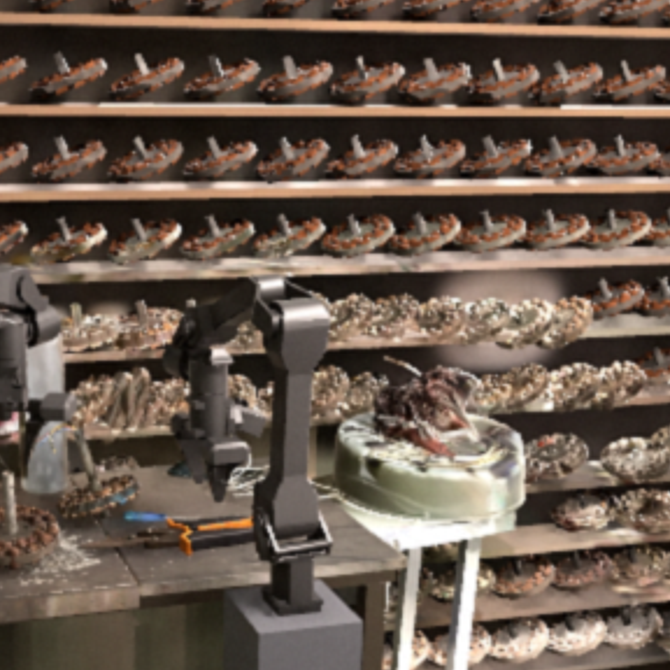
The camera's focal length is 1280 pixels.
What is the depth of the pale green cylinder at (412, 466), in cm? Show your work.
Real size ≈ 30.4 cm
Edges: (335, 465), (525, 469)
Apparent size = √((525 - 335)² + (469 - 465)²) = 190 px
Distance from the camera = focal length · real size / apparent size = 1280 · 30.4 / 190 = 204.8 cm
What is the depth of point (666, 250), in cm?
253.7
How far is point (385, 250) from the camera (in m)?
2.440
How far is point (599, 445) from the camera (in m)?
2.655
